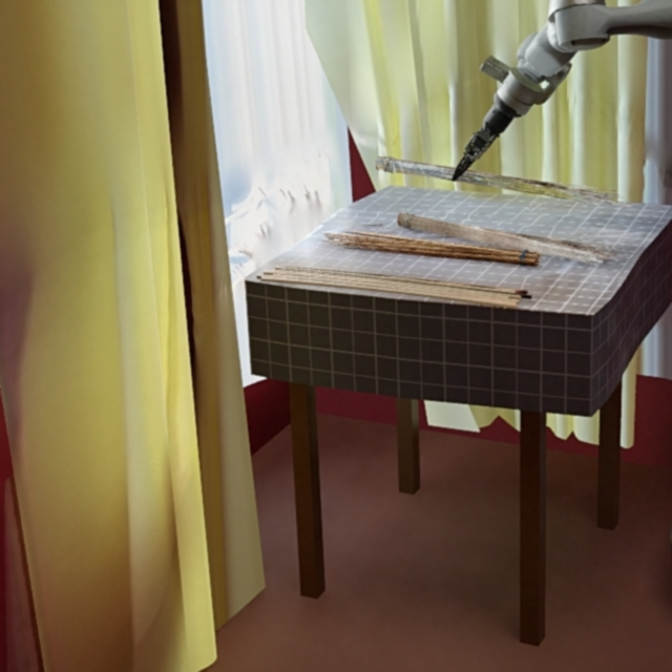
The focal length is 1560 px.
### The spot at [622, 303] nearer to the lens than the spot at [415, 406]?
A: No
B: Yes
B: Yes

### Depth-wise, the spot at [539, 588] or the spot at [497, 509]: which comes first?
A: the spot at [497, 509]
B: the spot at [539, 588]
B: the spot at [539, 588]

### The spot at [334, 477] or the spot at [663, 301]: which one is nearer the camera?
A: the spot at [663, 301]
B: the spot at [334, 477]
A: the spot at [663, 301]

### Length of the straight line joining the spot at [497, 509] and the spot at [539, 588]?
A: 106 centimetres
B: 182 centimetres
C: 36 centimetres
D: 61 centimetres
D: 61 centimetres

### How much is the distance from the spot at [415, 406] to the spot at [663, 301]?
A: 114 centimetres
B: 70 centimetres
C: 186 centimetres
B: 70 centimetres

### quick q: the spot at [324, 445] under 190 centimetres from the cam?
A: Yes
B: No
B: No

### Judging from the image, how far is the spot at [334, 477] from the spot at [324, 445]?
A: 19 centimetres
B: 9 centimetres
A: 19 centimetres

